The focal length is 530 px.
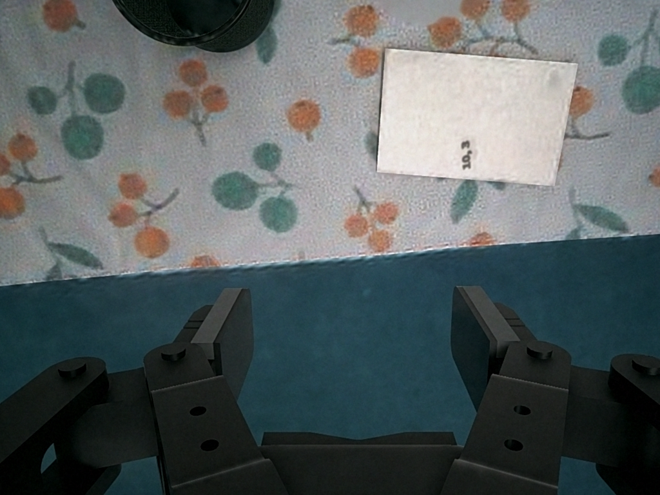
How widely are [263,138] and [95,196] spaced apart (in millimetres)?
147

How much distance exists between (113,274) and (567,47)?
40.3 cm

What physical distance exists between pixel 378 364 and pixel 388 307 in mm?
56

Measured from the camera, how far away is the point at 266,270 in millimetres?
448

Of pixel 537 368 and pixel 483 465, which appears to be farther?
pixel 537 368

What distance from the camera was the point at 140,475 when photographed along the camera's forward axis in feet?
1.680

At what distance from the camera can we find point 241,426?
0.254 ft

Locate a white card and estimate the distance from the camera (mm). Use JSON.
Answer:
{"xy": [499, 104], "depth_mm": 400}

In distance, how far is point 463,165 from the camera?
16.33 inches

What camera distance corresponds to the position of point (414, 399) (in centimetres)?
48.1

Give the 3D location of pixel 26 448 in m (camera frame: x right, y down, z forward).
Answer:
(-0.048, 0.032, 0.083)

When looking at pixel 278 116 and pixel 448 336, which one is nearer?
pixel 278 116

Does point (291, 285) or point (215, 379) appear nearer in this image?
point (215, 379)

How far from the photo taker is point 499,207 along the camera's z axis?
0.427 m

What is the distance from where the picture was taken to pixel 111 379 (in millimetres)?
110

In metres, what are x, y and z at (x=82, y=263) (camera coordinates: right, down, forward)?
(-0.210, 0.013, 0.449)

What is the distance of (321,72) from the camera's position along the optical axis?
40.0cm

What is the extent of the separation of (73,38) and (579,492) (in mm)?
591
